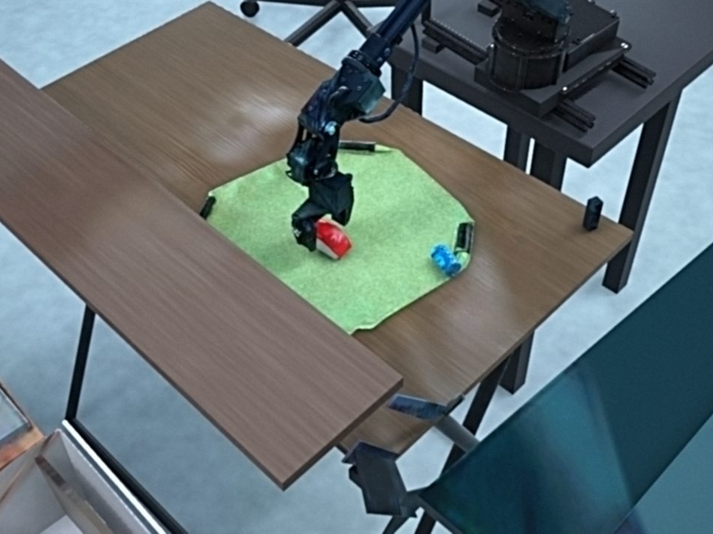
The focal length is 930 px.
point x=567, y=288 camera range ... 1.10 metres
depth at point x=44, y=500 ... 1.14 metres
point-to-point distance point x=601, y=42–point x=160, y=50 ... 0.67 metres
